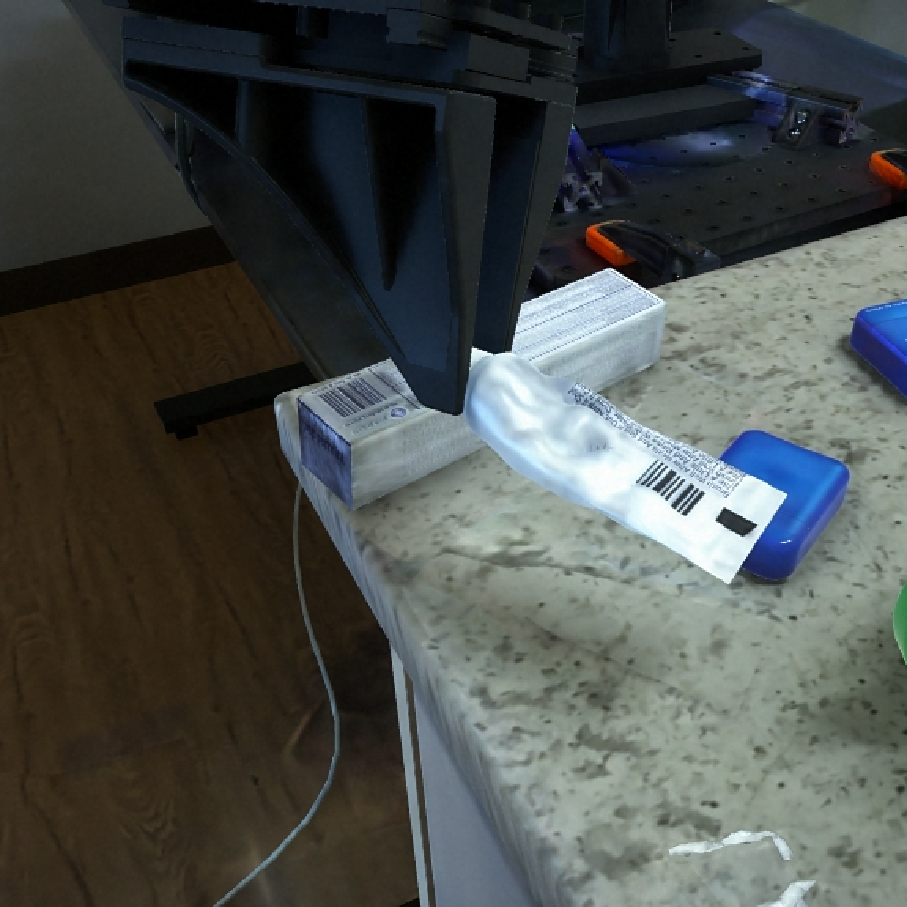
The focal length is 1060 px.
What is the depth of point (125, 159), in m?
2.04
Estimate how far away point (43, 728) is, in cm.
132.6
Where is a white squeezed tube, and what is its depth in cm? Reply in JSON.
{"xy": [663, 496], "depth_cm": 25.6}
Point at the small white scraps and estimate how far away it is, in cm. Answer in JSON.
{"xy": [751, 873], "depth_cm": 25.6}
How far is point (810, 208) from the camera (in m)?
0.66
